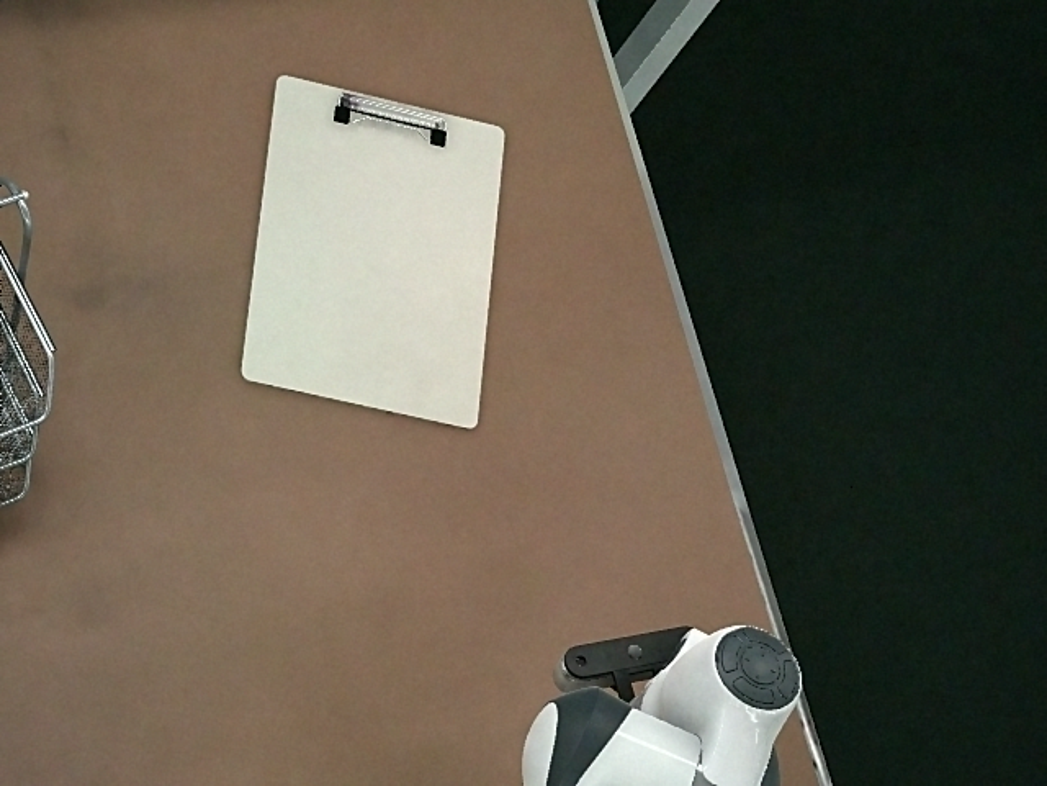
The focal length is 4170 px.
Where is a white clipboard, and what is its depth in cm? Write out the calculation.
Position in the image: (355, 184)
Endpoints: (256, 237), (492, 266)
Span in pixels = √((492 − 256)² + (266 − 237)²) = 238 px
Actual span ≈ 22.1 cm
Distance = focal length × actual span ÷ span in pixels = 4170 × 22.1 ÷ 238 = 387.2 cm
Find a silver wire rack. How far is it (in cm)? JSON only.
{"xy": [36, 415], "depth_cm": 341.3}
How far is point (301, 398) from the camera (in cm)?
368.1
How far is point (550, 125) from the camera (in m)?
3.877
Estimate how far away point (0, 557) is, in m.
3.529
